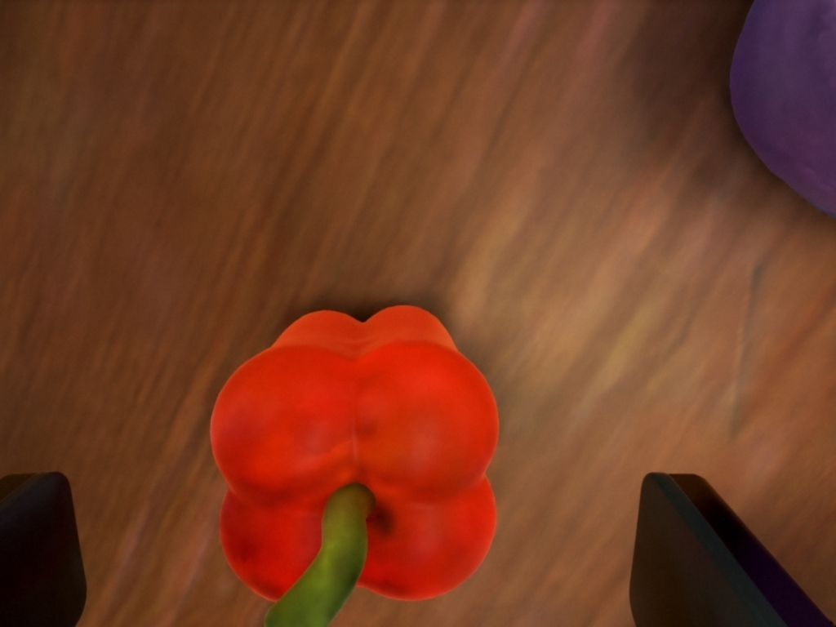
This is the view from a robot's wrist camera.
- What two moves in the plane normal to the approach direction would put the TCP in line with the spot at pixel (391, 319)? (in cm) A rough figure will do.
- Right 0 centimeters, up 2 centimeters
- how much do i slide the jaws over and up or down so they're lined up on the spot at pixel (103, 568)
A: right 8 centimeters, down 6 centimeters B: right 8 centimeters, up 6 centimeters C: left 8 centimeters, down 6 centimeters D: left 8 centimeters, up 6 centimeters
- C
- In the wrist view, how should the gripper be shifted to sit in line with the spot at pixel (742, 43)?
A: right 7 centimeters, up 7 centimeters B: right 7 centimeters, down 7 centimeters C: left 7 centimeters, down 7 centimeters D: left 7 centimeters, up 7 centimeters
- A
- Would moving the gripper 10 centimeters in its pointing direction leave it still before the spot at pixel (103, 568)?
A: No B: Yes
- A
